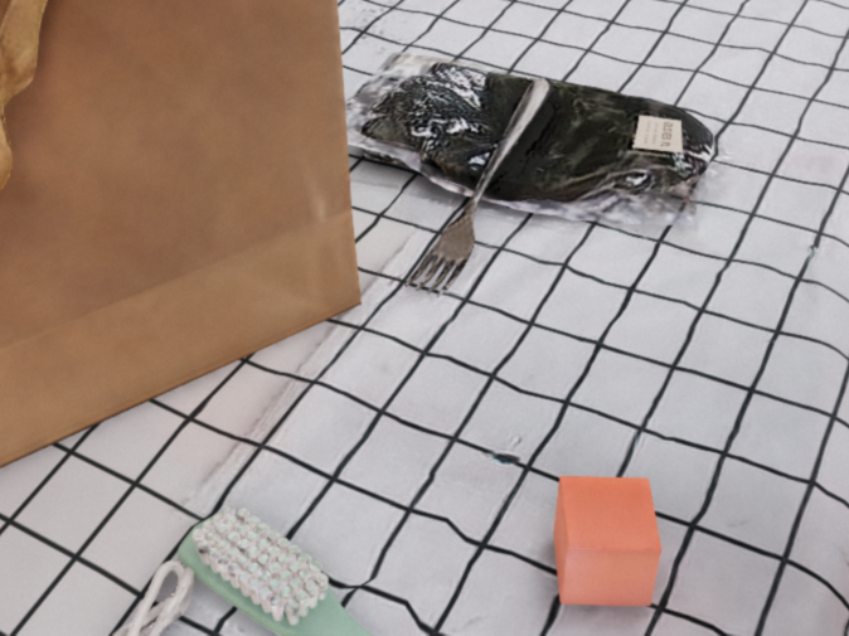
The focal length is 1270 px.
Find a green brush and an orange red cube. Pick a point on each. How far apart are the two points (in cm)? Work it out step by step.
Green brush: at (239, 550), depth ≈ 53.0 cm
Orange red cube: at (598, 537), depth ≈ 50.4 cm
Difference across the image ≈ 14.4 cm
Depth difference = 53.0 - 50.4 = 2.6 cm
Straight-line distance = √(difference across the image² + depth difference²) = √(14.4² + 2.6²) = 14.6 cm
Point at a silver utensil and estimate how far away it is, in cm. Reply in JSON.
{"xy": [542, 90], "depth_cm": 77.9}
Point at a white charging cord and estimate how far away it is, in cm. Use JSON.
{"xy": [176, 606], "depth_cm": 51.7}
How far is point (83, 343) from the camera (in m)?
0.595
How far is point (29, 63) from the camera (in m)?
0.472
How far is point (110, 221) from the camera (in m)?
0.566
